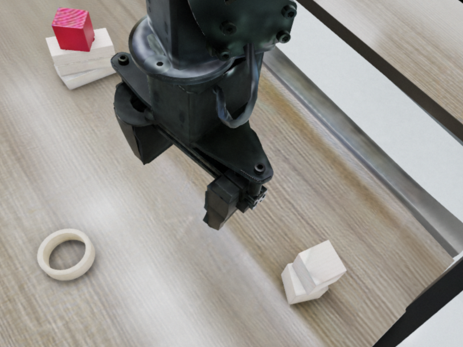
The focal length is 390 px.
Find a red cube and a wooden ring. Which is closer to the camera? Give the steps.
Red cube: pixel (77, 23), depth ≈ 38.4 cm
Wooden ring: pixel (87, 257), depth ≈ 32.8 cm
Depths: 32.8 < 38.4
Answer: wooden ring
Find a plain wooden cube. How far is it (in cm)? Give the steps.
Pixel: (323, 263)
Endpoints: (308, 248), (328, 284)
Apparent size = √((328 − 308)² + (284 − 248)²) = 41 px
True size ≈ 3.6 cm
Distance from the camera = focal length × true size ÷ apparent size = 390 × 3.6 ÷ 41 = 34.2 cm
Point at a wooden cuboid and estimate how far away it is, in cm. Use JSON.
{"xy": [77, 67], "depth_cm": 42.1}
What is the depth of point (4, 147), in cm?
38.4
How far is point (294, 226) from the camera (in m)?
0.395
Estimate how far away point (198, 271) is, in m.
0.354
